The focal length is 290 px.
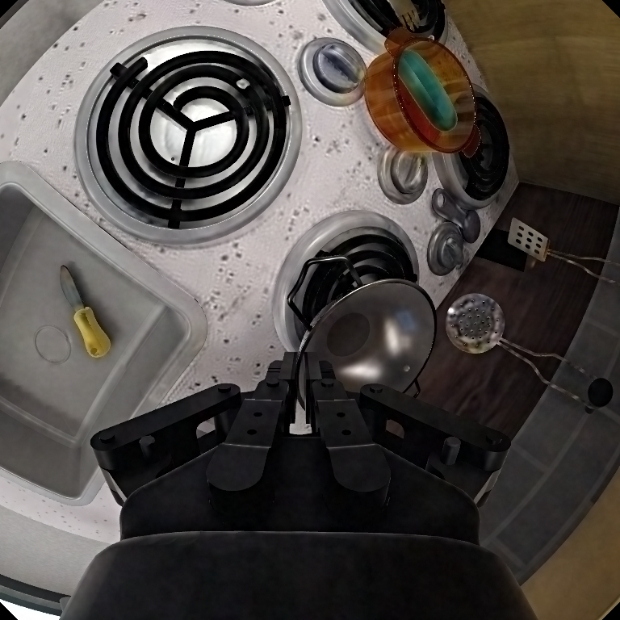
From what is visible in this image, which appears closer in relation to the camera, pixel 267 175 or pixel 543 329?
pixel 267 175

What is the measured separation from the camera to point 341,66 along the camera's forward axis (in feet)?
0.460

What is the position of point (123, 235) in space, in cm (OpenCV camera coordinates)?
(-10.6, -4.3, 14.0)

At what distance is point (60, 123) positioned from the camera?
0.095 m

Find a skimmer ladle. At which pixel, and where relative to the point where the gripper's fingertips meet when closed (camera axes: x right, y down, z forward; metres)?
[466, 303], offset (0.126, -0.038, 0.056)

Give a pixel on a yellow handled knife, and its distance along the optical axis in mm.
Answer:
[84, 317], 184 mm

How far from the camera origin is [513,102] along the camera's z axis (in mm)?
205

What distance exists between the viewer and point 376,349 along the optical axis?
200 millimetres

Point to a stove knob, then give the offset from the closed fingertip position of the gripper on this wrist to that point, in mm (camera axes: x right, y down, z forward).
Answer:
(337, 70), offset (22, -186, -6)

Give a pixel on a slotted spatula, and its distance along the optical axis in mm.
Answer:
(513, 236), 200 mm

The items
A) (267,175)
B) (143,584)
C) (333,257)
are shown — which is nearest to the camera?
(143,584)

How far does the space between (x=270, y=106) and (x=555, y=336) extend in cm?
27.8

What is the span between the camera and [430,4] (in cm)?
13.6

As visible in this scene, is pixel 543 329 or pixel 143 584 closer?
pixel 143 584

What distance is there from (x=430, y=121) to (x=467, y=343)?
170 millimetres

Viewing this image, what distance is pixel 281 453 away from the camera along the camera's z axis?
71 millimetres

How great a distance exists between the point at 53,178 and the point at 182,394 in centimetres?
16.9

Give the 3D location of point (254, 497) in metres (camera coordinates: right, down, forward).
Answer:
(-0.011, 0.038, 0.050)

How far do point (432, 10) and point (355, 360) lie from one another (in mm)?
303

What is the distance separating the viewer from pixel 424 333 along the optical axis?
0.182m

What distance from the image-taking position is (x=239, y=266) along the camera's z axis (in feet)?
0.594
